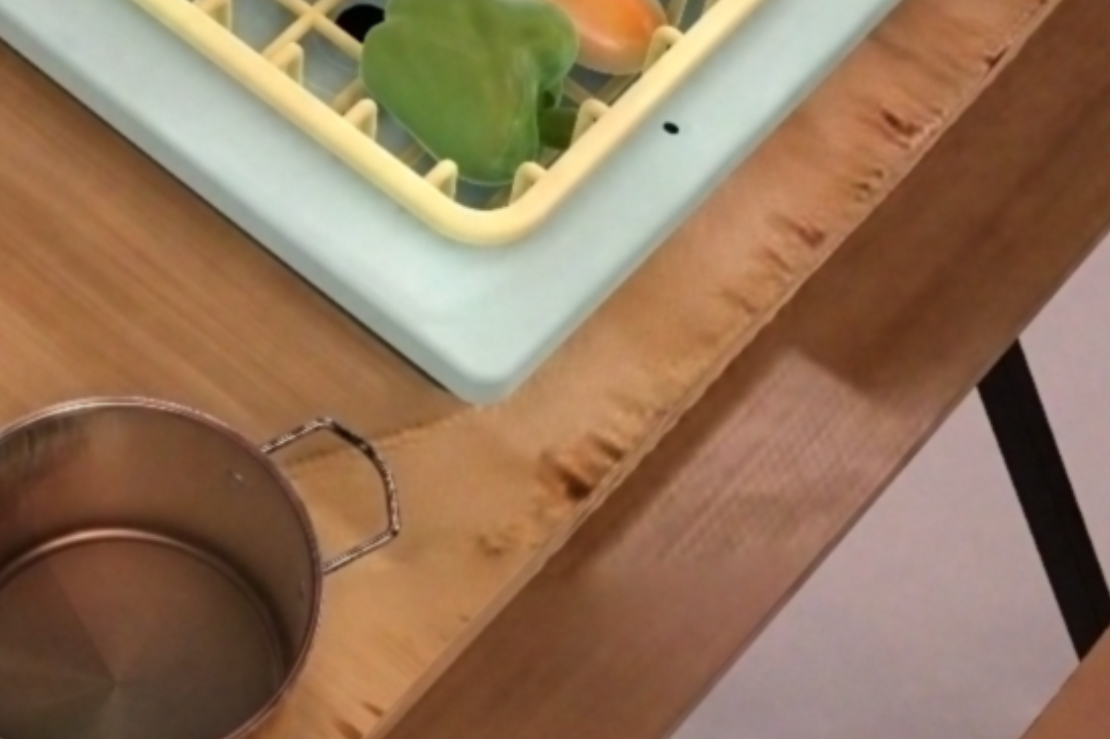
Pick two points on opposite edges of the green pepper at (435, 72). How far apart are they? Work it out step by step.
Actual span ≈ 5.3 cm
Endpoints: (360, 56), (559, 101)
Span in the image = √((559 − 360)² + (101 − 56)²) = 204 px
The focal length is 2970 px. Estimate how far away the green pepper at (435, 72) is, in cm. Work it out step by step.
Distance from the camera = focal length × actual span / span in the image = 2970 × 5.3 / 204 = 77.2 cm
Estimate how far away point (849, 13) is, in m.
0.77
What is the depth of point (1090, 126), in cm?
87.8
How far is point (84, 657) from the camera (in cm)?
75.0
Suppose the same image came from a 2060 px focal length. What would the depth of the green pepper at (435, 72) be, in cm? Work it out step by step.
Distance from the camera = focal length × actual span / span in the image = 2060 × 5.3 / 204 = 53.5 cm
